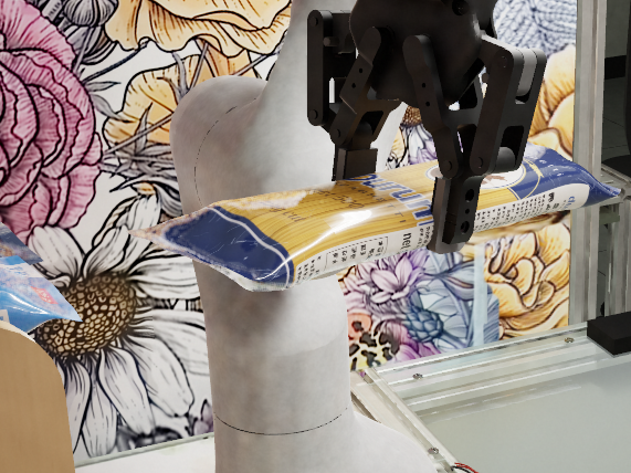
Operator: What distance separates the spot at pixel [502, 149] from the camera (cm)?
Robot: 60.8 cm.
Operator: Estimate how far from the lens the spot at pixel [213, 153] is. Measure in cm.
Robot: 92.2 cm.
Operator: Compute the depth of the spot at pixel [567, 189] in camera coordinates. Measure in cm.
Robot: 69.9 cm.
Operator: Does the camera see the spot at pixel [160, 420] at a greater distance than the spot at pixel [259, 103]? Return a boolean.
Robot: True
